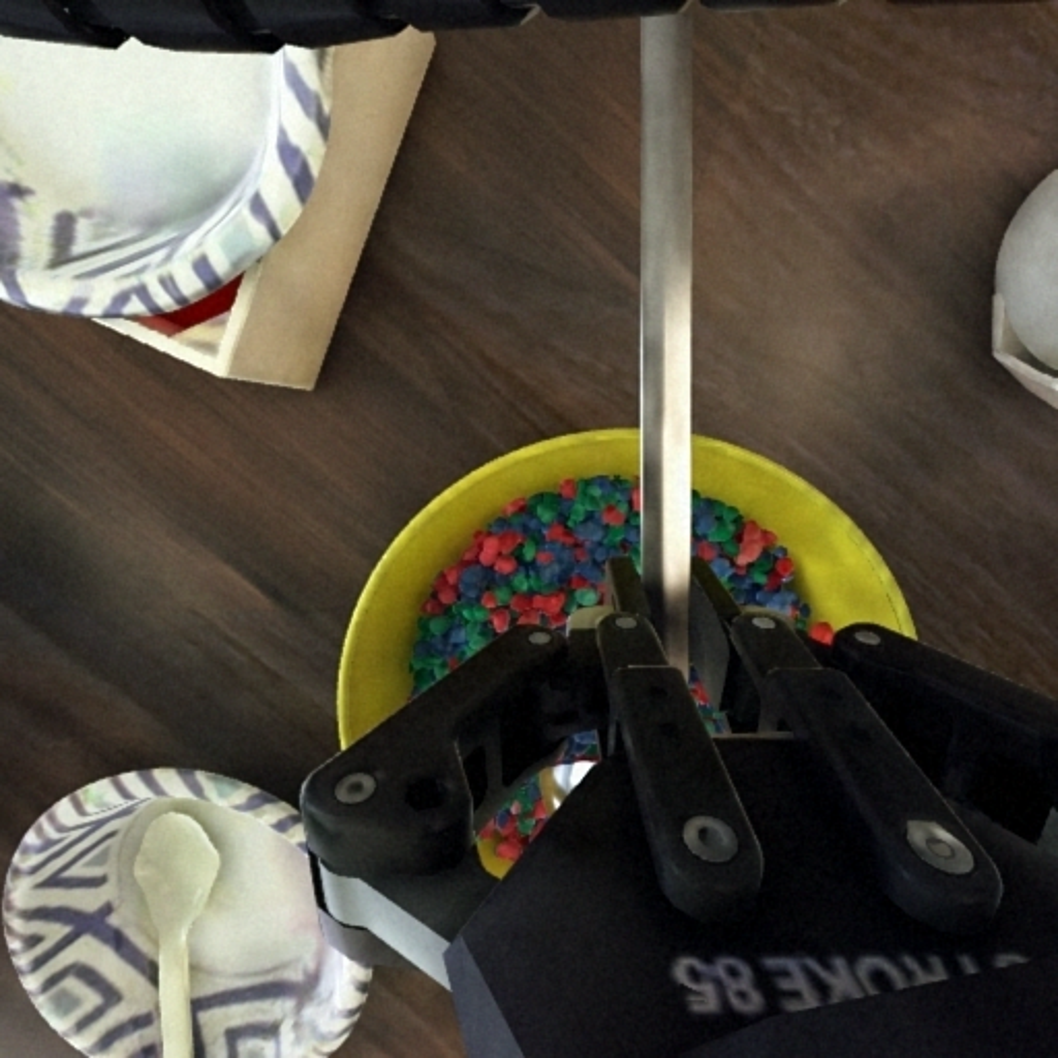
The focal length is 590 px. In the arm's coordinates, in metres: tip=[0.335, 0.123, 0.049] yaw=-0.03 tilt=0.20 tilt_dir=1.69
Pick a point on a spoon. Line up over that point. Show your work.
Spoon: pixel (189, 852)
Going straight down, the gripper lands at: (637, 558)
Offset right in the image ≈ -0.191 m
Offset up in the image ≈ -0.146 m
Image right, in the arm's axes = (cos(yaw), sin(yaw)) = (cos(-0.03), sin(-0.03)) = (1.000, -0.030)
Image up, in the arm's axes = (-sin(yaw), cos(yaw)) = (0.030, 1.000)
Move = offset right × image right + offset up × image up = -0.191 × (1.000, -0.030) + (-0.146) × (0.030, 1.000) = (-0.195, -0.140) m
Target = tip + move = (0.335, 0.123) + (-0.195, -0.140) = (0.140, -0.017) m
Distance to move = √((-0.195)² + (-0.140)²) = 0.240 m
Lined up already (within 0.02 m)? 0.240 ≥ 0.02, so no
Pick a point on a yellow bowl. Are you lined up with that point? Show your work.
Yellow bowl: pixel (364, 672)
Going straight down, the gripper lands at: (637, 558)
Offset right in the image ≈ -0.088 m
Offset up in the image ≈ -0.033 m
Image right, in the arm's axes = (cos(yaw), sin(yaw)) = (cos(-0.03), sin(-0.03)) = (1.000, -0.030)
Image up, in the arm's axes = (-sin(yaw), cos(yaw)) = (0.030, 1.000)
Move = offset right × image right + offset up × image up = -0.088 × (1.000, -0.030) + (-0.033) × (0.030, 1.000) = (-0.089, -0.030) m
Target = tip + move = (0.335, 0.123) + (-0.089, -0.030) = (0.246, 0.093) m
Distance to move = √((-0.089)² + (-0.030)²) = 0.094 m
Lined up (within 0.02 m)? 0.094 ≥ 0.02, so no
